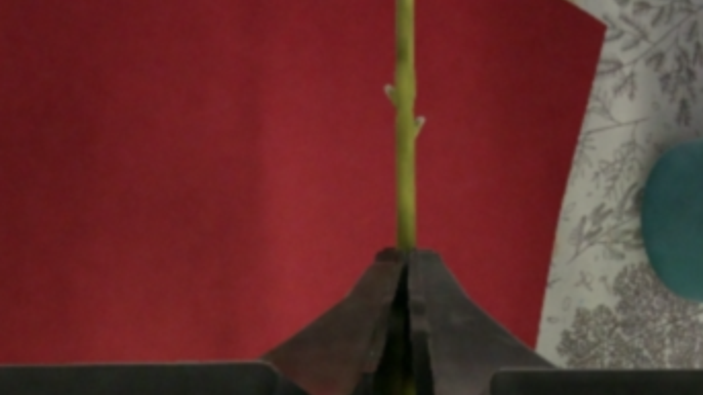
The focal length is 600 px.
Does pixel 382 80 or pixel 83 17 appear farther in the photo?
pixel 382 80

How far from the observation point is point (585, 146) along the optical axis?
31.9cm

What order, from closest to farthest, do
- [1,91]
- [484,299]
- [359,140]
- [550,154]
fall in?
1. [1,91]
2. [359,140]
3. [484,299]
4. [550,154]

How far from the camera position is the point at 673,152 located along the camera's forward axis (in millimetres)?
329

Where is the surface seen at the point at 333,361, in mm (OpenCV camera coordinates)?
(-2, 21, 79)

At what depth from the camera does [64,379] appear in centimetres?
3.2

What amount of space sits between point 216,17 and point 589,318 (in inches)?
9.33

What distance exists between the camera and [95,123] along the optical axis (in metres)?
0.223

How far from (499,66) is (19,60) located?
0.668 ft

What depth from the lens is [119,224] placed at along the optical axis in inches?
8.83

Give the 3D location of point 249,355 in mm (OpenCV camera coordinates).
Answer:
(-39, 61, 241)

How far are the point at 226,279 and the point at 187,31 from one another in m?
0.096

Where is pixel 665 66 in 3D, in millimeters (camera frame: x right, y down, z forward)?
(189, -79, 347)

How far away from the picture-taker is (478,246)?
0.937ft

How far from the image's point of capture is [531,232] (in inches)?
11.77

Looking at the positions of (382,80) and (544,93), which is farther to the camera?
(544,93)

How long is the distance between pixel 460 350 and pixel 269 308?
0.173m

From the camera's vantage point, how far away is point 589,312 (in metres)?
0.315

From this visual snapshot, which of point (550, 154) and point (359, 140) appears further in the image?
point (550, 154)

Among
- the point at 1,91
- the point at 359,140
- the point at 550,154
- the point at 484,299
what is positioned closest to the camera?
the point at 1,91

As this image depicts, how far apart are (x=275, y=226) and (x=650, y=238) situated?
0.691ft

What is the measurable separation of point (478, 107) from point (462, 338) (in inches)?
8.64

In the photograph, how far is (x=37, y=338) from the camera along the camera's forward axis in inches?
8.43
